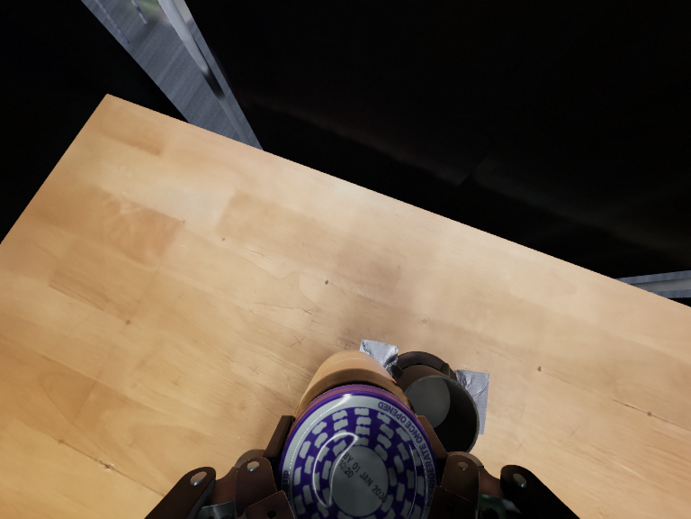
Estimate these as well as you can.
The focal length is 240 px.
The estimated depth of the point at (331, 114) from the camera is 636 mm.
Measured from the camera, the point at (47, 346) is 317 mm away.
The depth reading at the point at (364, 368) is 140 mm.
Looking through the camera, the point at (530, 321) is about 317 mm away.
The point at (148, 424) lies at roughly 297 mm from the camera.
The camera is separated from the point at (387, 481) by 98 mm.
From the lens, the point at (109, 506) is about 281 mm away.
